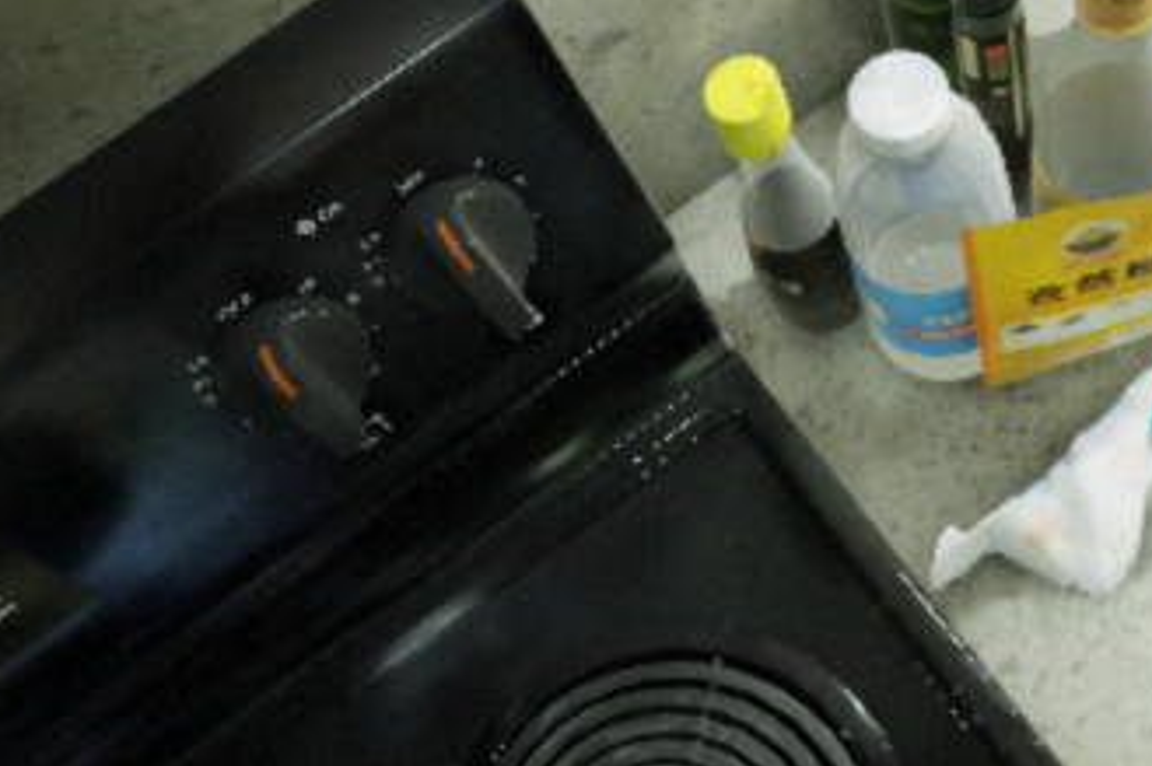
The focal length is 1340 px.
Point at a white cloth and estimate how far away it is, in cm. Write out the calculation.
Position in the image: (1087, 543)
Endpoints: (1047, 475), (1125, 573)
Size in the image = √((1125 − 1047)² + (573 − 475)²) = 125 px
True size ≈ 6.4 cm
Depth = focal length × true size / size in the image = 1340 × 6.4 / 125 = 68.6 cm
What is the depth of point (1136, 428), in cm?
63.6
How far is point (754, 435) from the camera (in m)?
0.67
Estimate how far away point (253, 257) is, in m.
0.45
